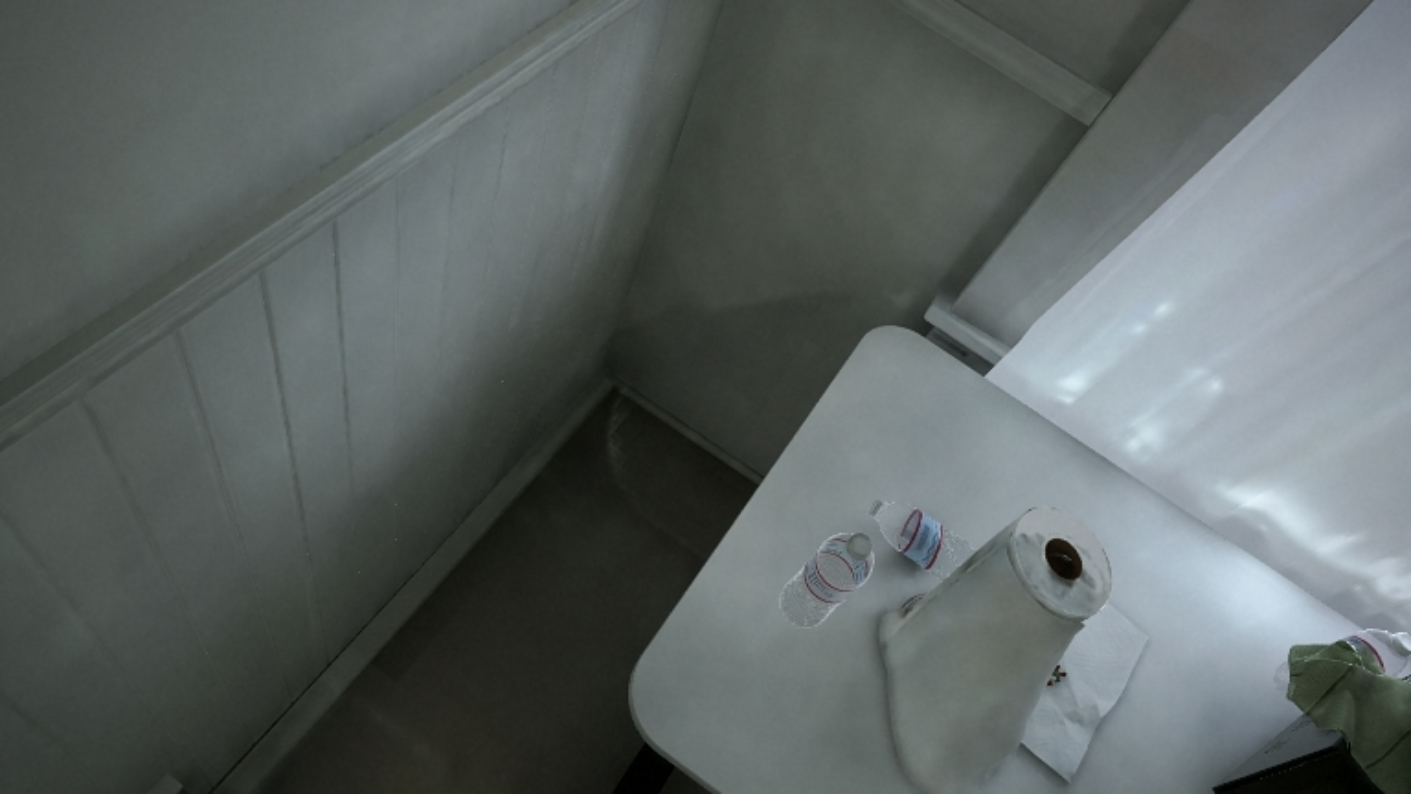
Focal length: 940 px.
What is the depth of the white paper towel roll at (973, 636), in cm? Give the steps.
Actual size ≈ 17.9 cm
Edges: (917, 602), (1046, 682)
Size in pixels = √((1046 - 917)² + (682 - 602)²) = 152 px
Depth = focal length × actual size / size in pixels = 940 × 17.9 / 152 = 110.7 cm
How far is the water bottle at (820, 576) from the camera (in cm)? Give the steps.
Actual size ≈ 6.2 cm
Edges: (805, 562), (844, 600)
Size in pixels = √((844 - 805)² + (600 - 562)²) = 54 px
Depth = focal length × actual size / size in pixels = 940 × 6.2 / 54 = 107.9 cm
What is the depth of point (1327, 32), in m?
1.02
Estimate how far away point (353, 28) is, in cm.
72.7
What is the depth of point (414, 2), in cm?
77.2
